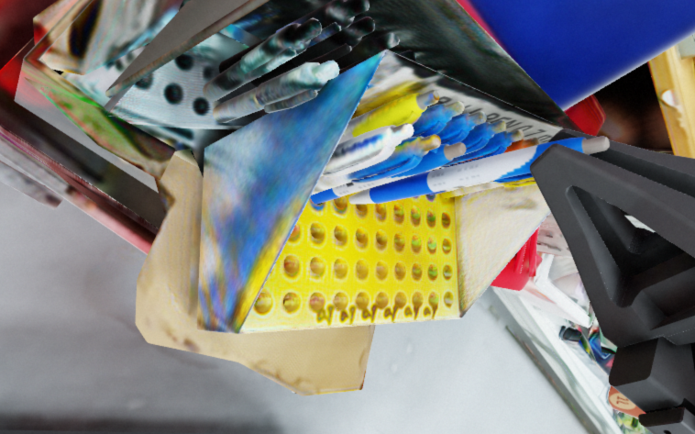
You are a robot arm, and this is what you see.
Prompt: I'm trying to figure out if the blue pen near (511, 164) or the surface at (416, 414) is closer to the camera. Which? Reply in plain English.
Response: The blue pen near (511, 164) is closer to the camera.

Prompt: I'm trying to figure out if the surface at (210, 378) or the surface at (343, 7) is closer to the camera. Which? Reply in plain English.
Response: The surface at (343, 7) is closer to the camera.

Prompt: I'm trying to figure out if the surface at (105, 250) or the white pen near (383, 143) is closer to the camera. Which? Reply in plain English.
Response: The white pen near (383, 143) is closer to the camera.

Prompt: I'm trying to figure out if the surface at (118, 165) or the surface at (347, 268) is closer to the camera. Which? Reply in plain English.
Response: The surface at (347, 268) is closer to the camera.

